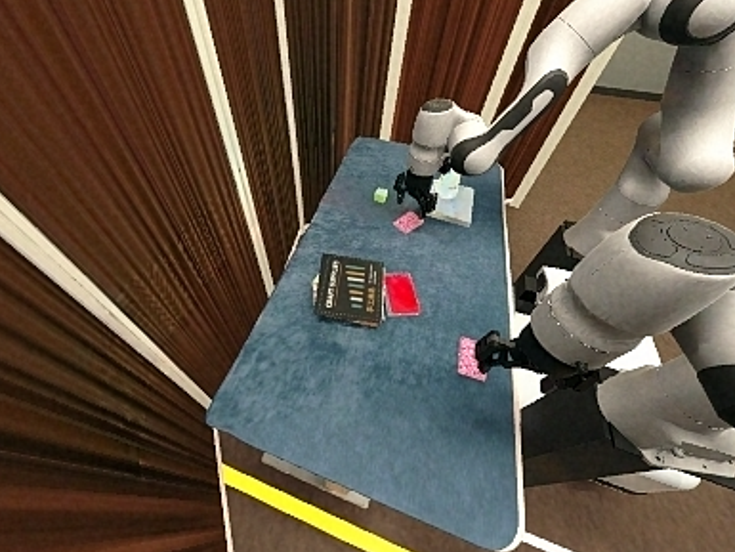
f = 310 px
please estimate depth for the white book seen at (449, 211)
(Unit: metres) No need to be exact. 1.04 metres.
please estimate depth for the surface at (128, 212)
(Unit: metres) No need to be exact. 0.58 metres.
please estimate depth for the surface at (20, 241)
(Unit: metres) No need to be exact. 0.39 metres.
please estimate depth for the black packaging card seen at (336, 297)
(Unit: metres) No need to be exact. 0.79 metres.
